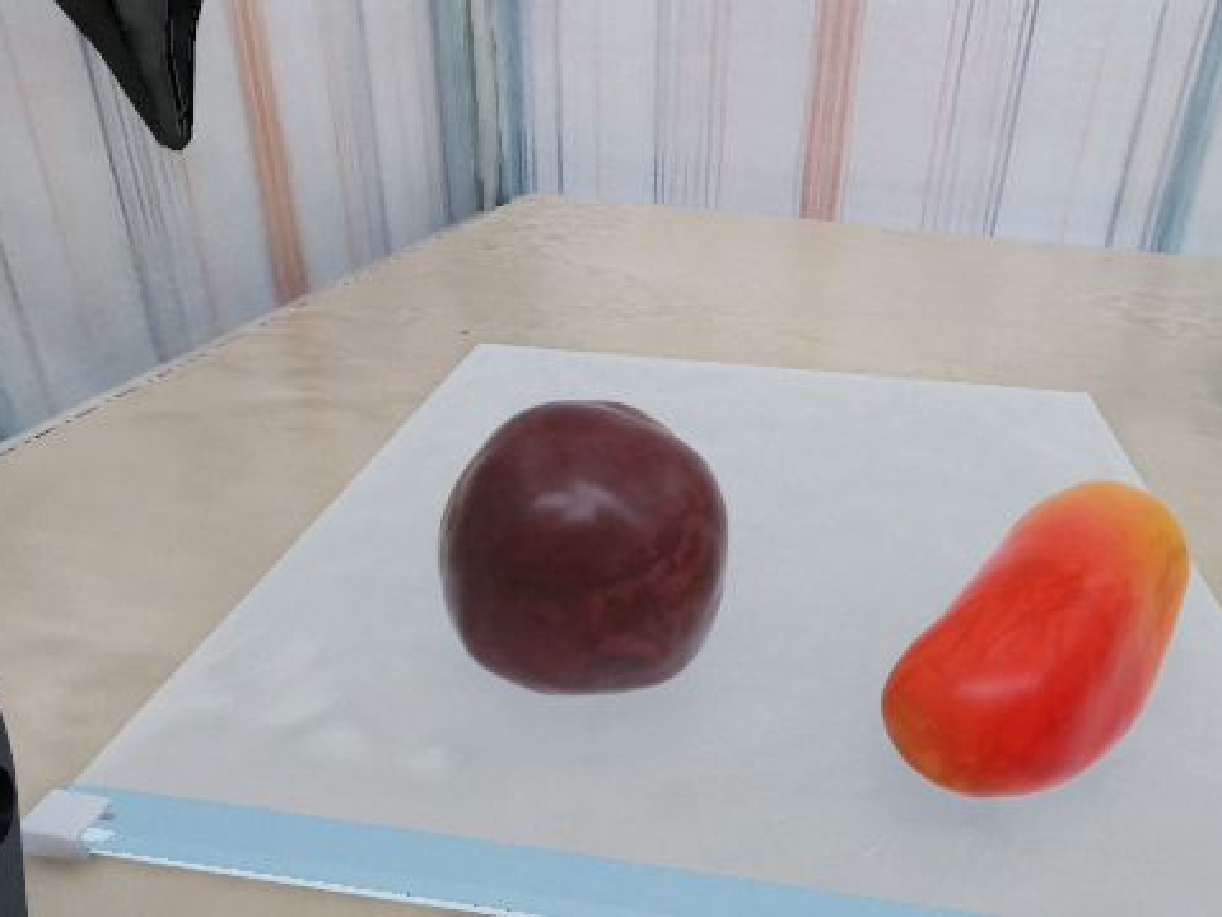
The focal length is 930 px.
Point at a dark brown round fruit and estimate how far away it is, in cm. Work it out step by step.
Pixel: (594, 576)
Edge pixels: (581, 400), (581, 695)
Span in the image = 695 - 400 = 295 px
Real span ≈ 7.0 cm
Depth = focal length · real span / span in the image = 930 · 7.0 / 295 = 22.1 cm
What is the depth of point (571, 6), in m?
0.759
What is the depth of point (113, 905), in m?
0.189
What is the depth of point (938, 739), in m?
0.191
